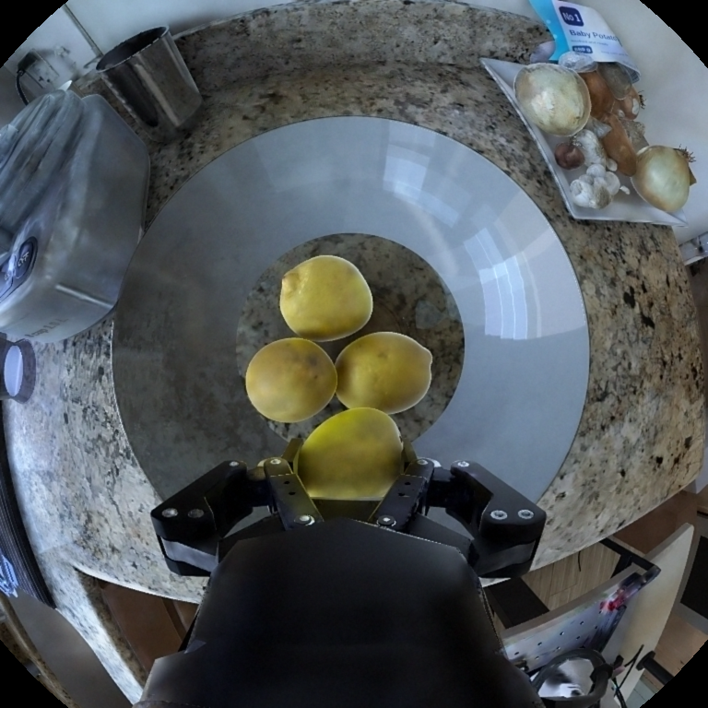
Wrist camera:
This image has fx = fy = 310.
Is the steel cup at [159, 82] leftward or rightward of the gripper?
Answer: For the steel cup at [159, 82], it's left.
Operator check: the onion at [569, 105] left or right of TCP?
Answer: Right, that's it.
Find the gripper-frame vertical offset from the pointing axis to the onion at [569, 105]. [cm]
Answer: Move the gripper 31.2 centimetres up.
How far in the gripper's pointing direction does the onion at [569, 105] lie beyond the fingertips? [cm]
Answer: Around 2.6 centimetres to go.
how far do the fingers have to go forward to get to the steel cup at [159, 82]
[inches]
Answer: The steel cup at [159, 82]: 1.2 inches.
